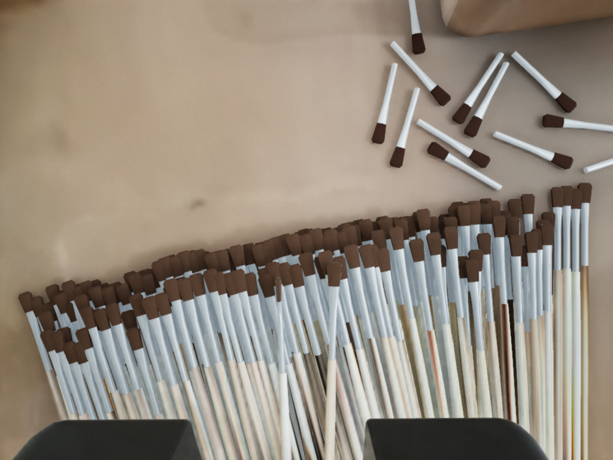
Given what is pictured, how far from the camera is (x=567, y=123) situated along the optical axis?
18.8 centimetres

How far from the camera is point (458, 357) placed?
0.592ft

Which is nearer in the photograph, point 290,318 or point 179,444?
point 179,444

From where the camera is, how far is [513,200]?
0.19 m

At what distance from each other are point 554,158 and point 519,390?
0.11 m

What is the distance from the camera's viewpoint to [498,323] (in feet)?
0.60

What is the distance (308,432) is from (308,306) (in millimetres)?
55

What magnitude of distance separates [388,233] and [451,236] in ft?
0.09

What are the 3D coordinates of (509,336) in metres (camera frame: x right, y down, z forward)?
(0.094, 0.049, 0.174)

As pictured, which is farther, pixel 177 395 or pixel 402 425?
pixel 177 395

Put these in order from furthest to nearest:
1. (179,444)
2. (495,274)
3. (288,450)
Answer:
(495,274) → (288,450) → (179,444)

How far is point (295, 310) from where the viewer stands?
16.5 centimetres

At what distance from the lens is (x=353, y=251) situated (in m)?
0.16

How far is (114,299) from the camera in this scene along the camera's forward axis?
18.1 centimetres

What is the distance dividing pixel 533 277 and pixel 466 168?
60 millimetres

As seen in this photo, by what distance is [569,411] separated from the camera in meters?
0.18

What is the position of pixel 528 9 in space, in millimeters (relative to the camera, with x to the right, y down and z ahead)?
(97, -96, 164)
